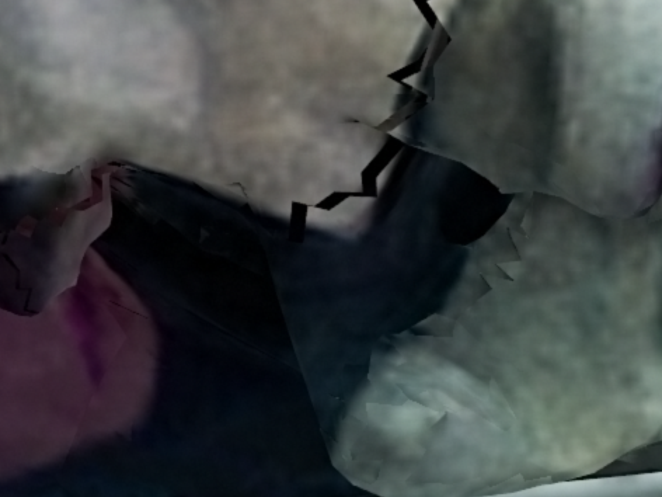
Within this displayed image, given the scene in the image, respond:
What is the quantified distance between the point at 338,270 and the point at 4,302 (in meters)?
0.04

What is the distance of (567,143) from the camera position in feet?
1.53

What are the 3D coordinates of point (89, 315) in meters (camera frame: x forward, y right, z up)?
(0.534, -0.034, -0.009)

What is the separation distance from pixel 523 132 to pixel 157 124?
0.146ft

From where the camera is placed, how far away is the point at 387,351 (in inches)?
18.65

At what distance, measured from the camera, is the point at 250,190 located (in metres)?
0.47

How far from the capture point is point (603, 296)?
1.601ft

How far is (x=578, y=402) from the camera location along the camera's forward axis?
18.85 inches

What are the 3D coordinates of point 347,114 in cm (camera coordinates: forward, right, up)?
(46.7, 0.2, 1.6)

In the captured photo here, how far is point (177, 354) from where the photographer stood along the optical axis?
534mm

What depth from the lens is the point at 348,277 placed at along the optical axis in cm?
48.0

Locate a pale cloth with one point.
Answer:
(586, 47)

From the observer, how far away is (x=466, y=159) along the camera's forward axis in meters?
0.47
